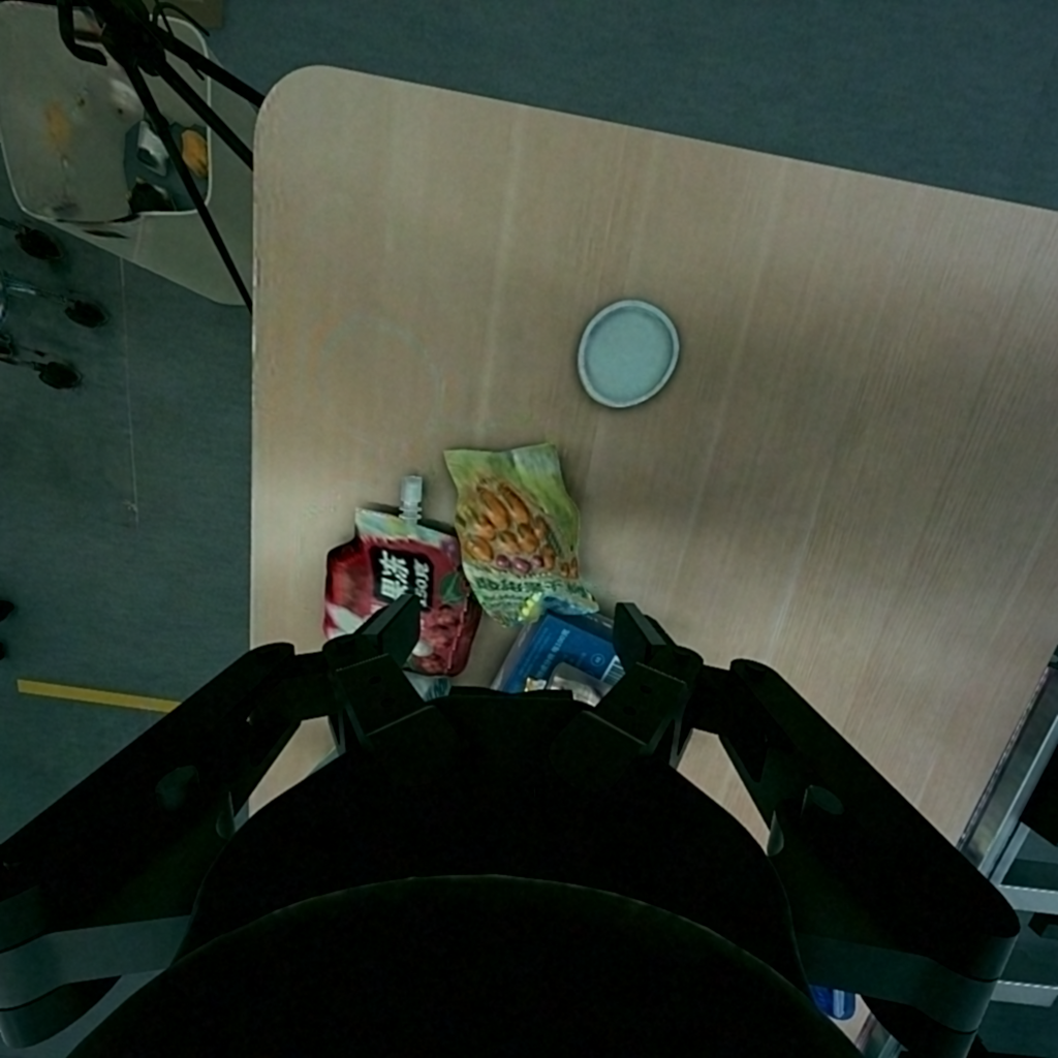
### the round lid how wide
About 7 centimetres.

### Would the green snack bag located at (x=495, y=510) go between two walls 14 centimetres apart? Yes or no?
Yes.

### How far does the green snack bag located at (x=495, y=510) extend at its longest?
About 13 centimetres.

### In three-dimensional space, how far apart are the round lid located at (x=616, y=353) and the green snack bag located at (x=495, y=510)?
About 15 centimetres.

